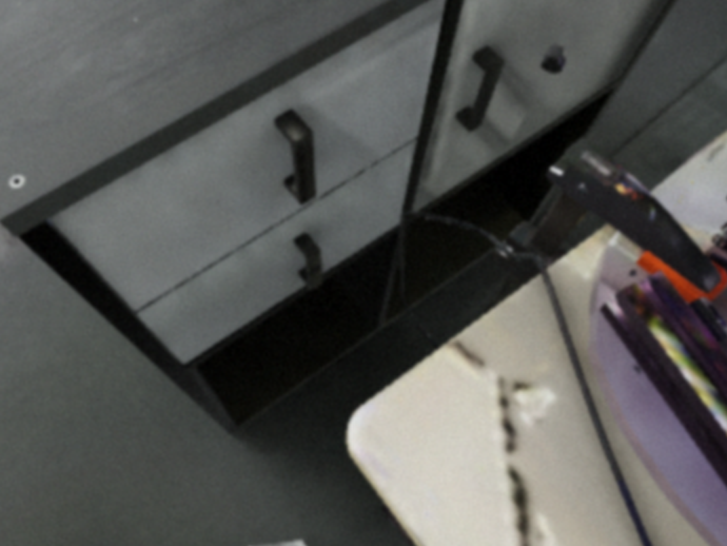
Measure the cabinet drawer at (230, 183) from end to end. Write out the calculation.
Real span: about 31.9 cm
Edges: (91, 265), (431, 68)
Span in pixels = sqrt((431 - 91)^2 + (265 - 68)^2) = 393 px
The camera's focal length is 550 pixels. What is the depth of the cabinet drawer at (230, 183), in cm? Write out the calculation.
Distance from the camera = focal length * real span / span in pixels = 550 * 31.9 / 393 = 44.6 cm
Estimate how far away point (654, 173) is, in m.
1.20
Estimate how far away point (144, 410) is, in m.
1.05
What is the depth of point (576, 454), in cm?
28.3
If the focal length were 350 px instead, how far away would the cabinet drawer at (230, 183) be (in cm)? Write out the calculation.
Distance from the camera = focal length * real span / span in pixels = 350 * 31.9 / 393 = 28.4 cm
